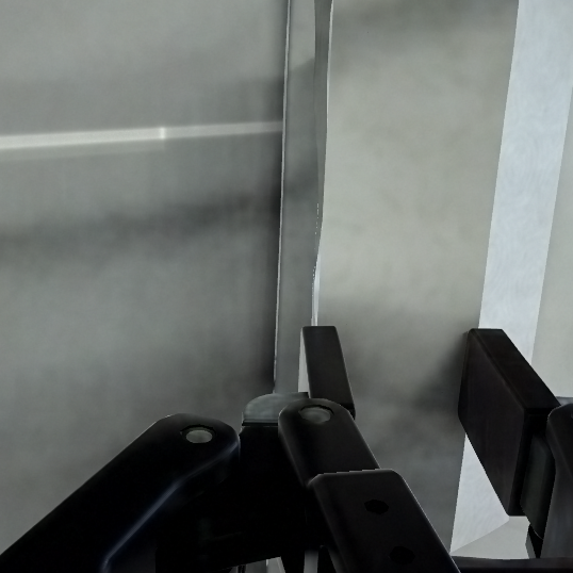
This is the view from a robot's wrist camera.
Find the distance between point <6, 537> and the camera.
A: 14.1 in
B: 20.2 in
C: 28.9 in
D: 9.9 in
D: 9.9 in
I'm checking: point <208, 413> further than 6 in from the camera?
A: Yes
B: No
A: Yes
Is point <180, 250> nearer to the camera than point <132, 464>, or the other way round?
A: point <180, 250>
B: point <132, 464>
B: point <132, 464>
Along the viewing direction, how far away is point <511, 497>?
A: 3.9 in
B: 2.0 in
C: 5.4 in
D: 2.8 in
C: 5.4 in
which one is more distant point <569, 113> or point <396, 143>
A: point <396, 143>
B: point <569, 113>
B: point <569, 113>
